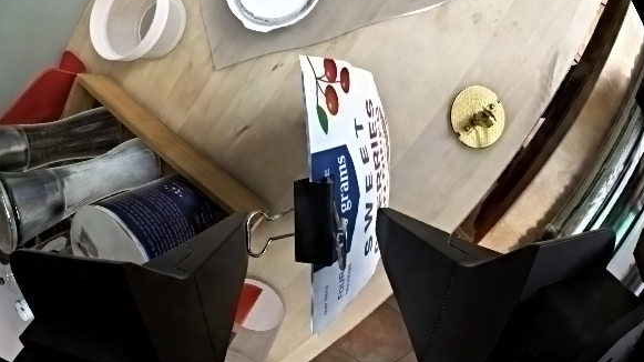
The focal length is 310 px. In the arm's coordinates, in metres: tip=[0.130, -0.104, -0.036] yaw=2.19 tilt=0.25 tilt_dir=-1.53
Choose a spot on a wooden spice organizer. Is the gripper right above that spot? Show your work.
Wooden spice organizer: pixel (198, 173)
Going straight down, the gripper lands at: (315, 218)
Error right in the picture ≈ -0.128 m
Error up in the picture ≈ -0.013 m, ignoring height (the point only appears above the landing spot because of the viewpoint)
Picture right, in the arm's axes = (cos(yaw), sin(yaw)) = (cos(2.19), sin(2.19)) = (-0.580, 0.814)
Picture up, in the arm's axes = (-sin(yaw), cos(yaw)) = (-0.814, -0.580)
Move = error right × picture right + error up × picture up = -0.128 × (-0.580, 0.814) + (-0.013) × (-0.814, -0.580) = (0.085, -0.097) m
Goal = tip + move = (0.130, -0.104) + (0.085, -0.097) = (0.215, -0.201) m
Length of the move = √(0.085² + (-0.097)²) = 0.129 m
Lined up (within 0.02 m)? 0.129 ≥ 0.02, so no
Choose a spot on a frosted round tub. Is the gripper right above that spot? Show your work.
Frosted round tub: pixel (138, 22)
Going straight down, the gripper lands at: (315, 218)
Error right in the picture ≈ -0.230 m
Error up in the picture ≈ 0.159 m
Picture right, in the arm's axes = (cos(yaw), sin(yaw)) = (cos(2.19), sin(2.19)) = (-0.580, 0.814)
Picture up, in the arm's axes = (-sin(yaw), cos(yaw)) = (-0.814, -0.580)
Move = error right × picture right + error up × picture up = -0.230 × (-0.580, 0.814) + 0.159 × (-0.814, -0.580) = (0.004, -0.279) m
Goal = tip + move = (0.130, -0.104) + (0.004, -0.279) = (0.134, -0.383) m
Length of the move = √(0.004² + (-0.279)²) = 0.279 m
Lined up (within 0.02 m)? 0.279 ≥ 0.02, so no
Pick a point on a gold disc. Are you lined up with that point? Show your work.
Gold disc: pixel (466, 111)
Going straight down, the gripper lands at: (315, 218)
Error right in the picture ≈ 0.120 m
Error up in the picture ≈ 0.042 m
Picture right, in the arm's axes = (cos(yaw), sin(yaw)) = (cos(2.19), sin(2.19)) = (-0.580, 0.814)
Picture up, in the arm's axes = (-sin(yaw), cos(yaw)) = (-0.814, -0.580)
Move = error right × picture right + error up × picture up = 0.120 × (-0.580, 0.814) + 0.042 × (-0.814, -0.580) = (-0.104, 0.073) m
Goal = tip + move = (0.130, -0.104) + (-0.104, 0.073) = (0.026, -0.031) m
Length of the move = √((-0.104)² + 0.073²) = 0.127 m
Lined up (within 0.02 m)? 0.127 ≥ 0.02, so no
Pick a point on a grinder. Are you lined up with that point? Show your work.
Grinder: pixel (62, 190)
Going straight down, the gripper lands at: (315, 218)
Error right in the picture ≈ -0.207 m
Error up in the picture ≈ -0.010 m, ignoring height (the point only appears above the landing spot because of the viewpoint)
Picture right, in the arm's axes = (cos(yaw), sin(yaw)) = (cos(2.19), sin(2.19)) = (-0.580, 0.814)
Picture up, in the arm's axes = (-sin(yaw), cos(yaw)) = (-0.814, -0.580)
Move = error right × picture right + error up × picture up = -0.207 × (-0.580, 0.814) + (-0.010) × (-0.814, -0.580) = (0.128, -0.163) m
Goal = tip + move = (0.130, -0.104) + (0.128, -0.163) = (0.258, -0.267) m
Length of the move = √(0.128² + (-0.163)²) = 0.207 m
Lined up (within 0.02 m)? 0.207 ≥ 0.02, so no
